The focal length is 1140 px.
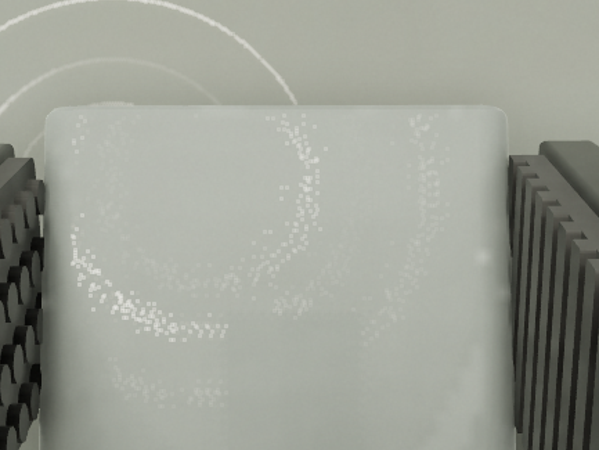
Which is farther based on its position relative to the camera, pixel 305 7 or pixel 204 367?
pixel 305 7

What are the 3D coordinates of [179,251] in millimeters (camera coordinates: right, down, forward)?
(-10, 2, 98)

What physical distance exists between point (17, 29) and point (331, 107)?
6.5cm

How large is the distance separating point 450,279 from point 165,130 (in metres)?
0.03

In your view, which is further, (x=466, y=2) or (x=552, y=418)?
(x=466, y=2)

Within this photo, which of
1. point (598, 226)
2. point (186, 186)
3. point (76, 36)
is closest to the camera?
point (598, 226)

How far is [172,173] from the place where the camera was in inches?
3.87

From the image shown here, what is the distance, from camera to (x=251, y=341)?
0.10 metres

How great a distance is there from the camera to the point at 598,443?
2.71 inches

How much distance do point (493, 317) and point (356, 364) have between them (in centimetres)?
1.2

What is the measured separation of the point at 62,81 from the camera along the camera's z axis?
0.486 feet

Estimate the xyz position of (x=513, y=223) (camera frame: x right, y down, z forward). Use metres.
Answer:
(0.019, 0.000, 0.099)

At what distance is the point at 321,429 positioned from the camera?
9.5cm

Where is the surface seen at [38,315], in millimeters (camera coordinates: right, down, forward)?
(-22, 8, 97)

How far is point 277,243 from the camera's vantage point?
98 millimetres

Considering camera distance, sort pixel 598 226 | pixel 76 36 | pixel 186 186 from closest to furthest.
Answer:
pixel 598 226
pixel 186 186
pixel 76 36

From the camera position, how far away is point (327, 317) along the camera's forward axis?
0.10 metres

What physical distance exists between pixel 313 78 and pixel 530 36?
0.03 m

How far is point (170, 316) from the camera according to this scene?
0.10 meters

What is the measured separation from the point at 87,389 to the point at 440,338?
30 mm

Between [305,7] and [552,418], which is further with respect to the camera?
[305,7]

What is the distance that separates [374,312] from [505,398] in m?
0.01

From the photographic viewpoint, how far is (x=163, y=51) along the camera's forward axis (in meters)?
0.15
